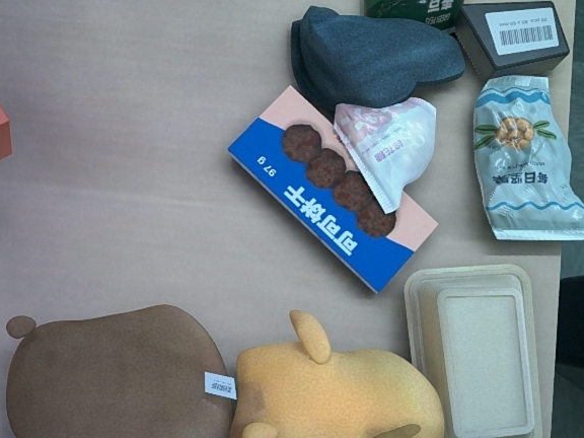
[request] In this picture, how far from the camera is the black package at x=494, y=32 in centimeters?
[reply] 73.9 cm
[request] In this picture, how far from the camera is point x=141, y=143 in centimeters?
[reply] 79.2 cm
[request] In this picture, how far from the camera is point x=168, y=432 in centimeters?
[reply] 66.3 cm
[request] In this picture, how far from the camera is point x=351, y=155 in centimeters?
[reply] 74.1 cm
